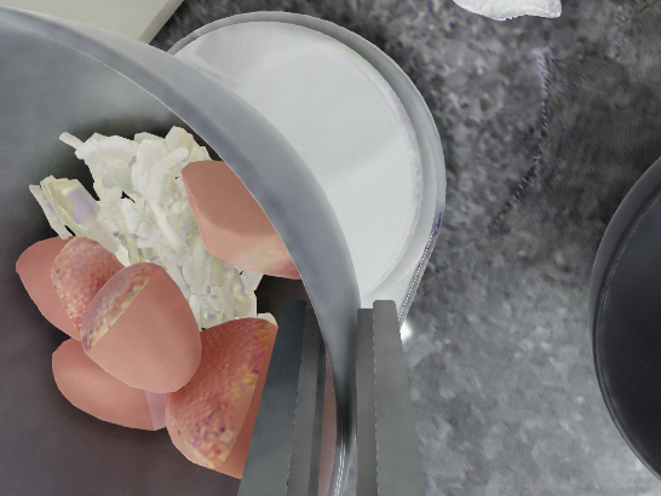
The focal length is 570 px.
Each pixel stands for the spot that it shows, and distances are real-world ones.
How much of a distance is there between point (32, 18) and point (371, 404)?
0.081m

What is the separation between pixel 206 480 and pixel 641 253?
0.669ft

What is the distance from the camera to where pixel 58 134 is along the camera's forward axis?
6.82 inches

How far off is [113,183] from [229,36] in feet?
0.311

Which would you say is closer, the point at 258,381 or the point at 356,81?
the point at 258,381

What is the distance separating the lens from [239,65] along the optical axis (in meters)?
0.238

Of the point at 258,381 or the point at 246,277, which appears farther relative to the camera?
the point at 246,277

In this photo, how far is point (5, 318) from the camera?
0.188 m

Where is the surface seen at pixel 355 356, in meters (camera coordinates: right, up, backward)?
(0.005, -0.020, -0.107)

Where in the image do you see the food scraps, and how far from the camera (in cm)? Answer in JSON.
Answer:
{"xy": [225, 282], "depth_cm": 17.0}

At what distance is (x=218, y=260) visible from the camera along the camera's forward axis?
6.53 inches

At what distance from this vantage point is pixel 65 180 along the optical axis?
17.4cm

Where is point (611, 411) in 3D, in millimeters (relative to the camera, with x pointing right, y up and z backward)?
(104, -60, -209)

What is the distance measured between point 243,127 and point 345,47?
0.144m

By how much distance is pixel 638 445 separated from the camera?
0.214 meters

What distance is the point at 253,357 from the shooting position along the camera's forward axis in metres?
0.155

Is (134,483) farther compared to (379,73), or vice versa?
(379,73)

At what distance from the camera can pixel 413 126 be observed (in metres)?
0.242
